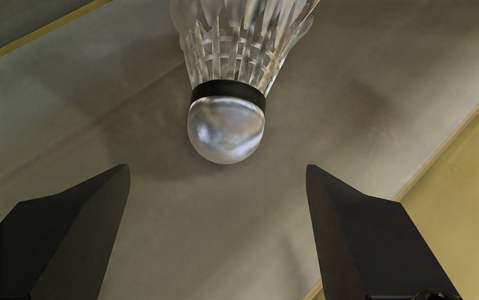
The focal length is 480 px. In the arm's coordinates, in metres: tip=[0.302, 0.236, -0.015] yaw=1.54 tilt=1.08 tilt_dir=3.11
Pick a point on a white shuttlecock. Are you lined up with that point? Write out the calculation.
White shuttlecock: at (236, 113)
Where the gripper would land if lowered vertically: (222, 253)
Error right in the picture ≈ 0.005 m
Error up in the picture ≈ 0.038 m
Picture right, in the arm's axes = (cos(yaw), sin(yaw)) = (cos(1.54), sin(1.54)) = (0.031, 1.000)
Picture up, in the arm's axes = (-sin(yaw), cos(yaw)) = (-1.000, 0.031)
Move = error right × picture right + error up × picture up = 0.005 × (0.031, 1.000) + 0.038 × (-1.000, 0.031) = (-0.038, 0.006) m
Target = tip + move = (0.302, 0.236) + (-0.038, 0.006) = (0.264, 0.242) m
Length of the move = √((-0.038)² + 0.006²) = 0.038 m
Lined up (within 0.02 m)? 0.038 ≥ 0.02, so no
